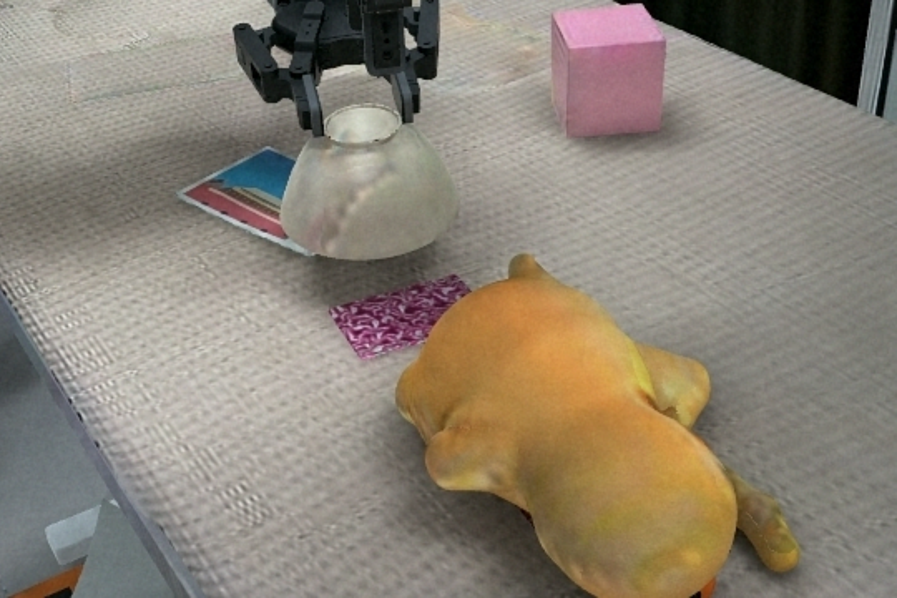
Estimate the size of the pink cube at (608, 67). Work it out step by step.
Actual span ≈ 9.8 cm
Edges: (608, 6), (608, 134)
Apparent span = 134 - 6 = 128 px
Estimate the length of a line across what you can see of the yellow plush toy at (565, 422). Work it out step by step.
Actual span ≈ 19.4 cm
Edges: (433, 327), (774, 571)
Apparent span = sqrt((774 - 433)^2 + (571 - 327)^2) = 419 px
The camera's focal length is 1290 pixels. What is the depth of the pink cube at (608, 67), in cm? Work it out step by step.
Depth = focal length * actual span / apparent span = 1290 * 9.8 / 128 = 98.8 cm
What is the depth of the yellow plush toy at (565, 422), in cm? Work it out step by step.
Depth = focal length * actual span / apparent span = 1290 * 19.4 / 419 = 59.7 cm
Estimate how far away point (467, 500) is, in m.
0.650
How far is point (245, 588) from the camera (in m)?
0.612
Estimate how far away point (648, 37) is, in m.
0.924
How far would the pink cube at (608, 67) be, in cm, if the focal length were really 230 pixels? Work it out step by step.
Depth = focal length * actual span / apparent span = 230 * 9.8 / 128 = 17.6 cm
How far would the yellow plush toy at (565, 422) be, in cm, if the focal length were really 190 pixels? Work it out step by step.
Depth = focal length * actual span / apparent span = 190 * 19.4 / 419 = 8.8 cm
